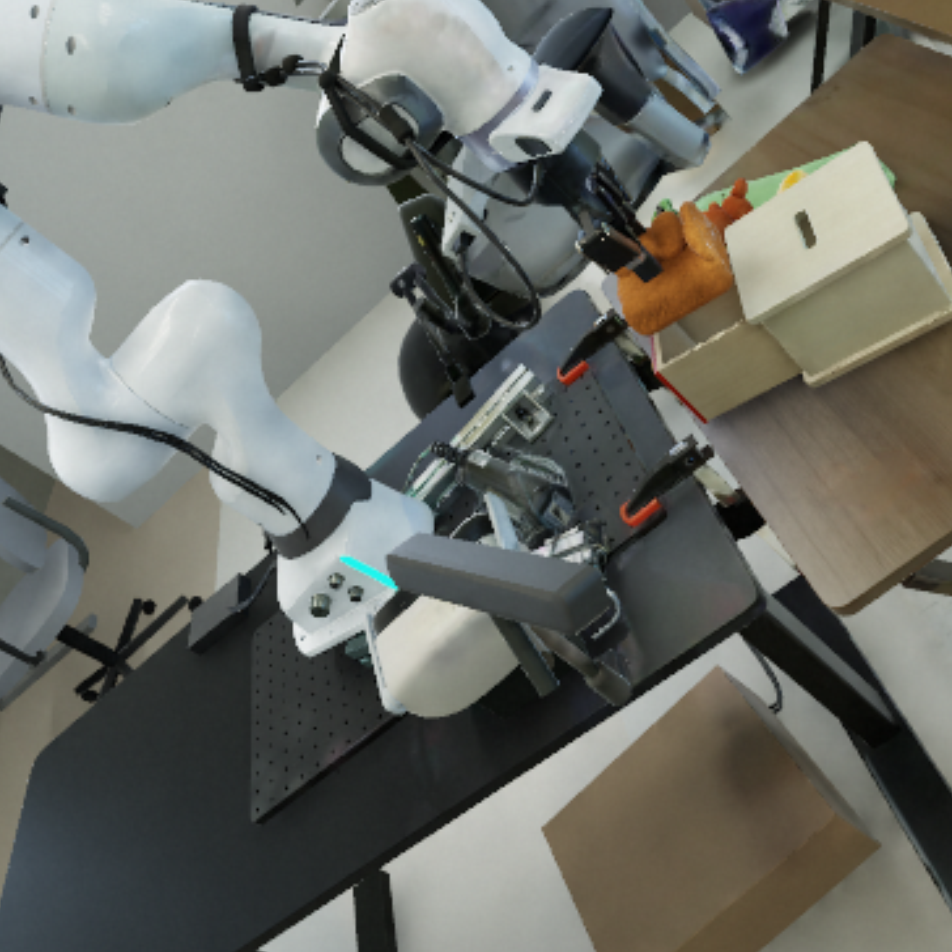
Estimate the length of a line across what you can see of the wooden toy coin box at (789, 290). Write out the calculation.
Physical size ~ 29.2 cm
Opposite edges: (651, 364), (925, 220)
Size in the image = sqrt((925 - 651)**2 + (364 - 220)**2) = 310 px
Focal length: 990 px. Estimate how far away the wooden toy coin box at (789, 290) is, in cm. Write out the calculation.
Distance = focal length * physical size / size in the image = 990 * 29.2 / 310 = 93.3 cm
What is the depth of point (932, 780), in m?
1.326
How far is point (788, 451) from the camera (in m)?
0.915
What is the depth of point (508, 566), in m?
0.588
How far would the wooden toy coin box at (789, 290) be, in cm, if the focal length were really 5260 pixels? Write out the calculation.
Distance = focal length * physical size / size in the image = 5260 * 29.2 / 310 = 495.5 cm
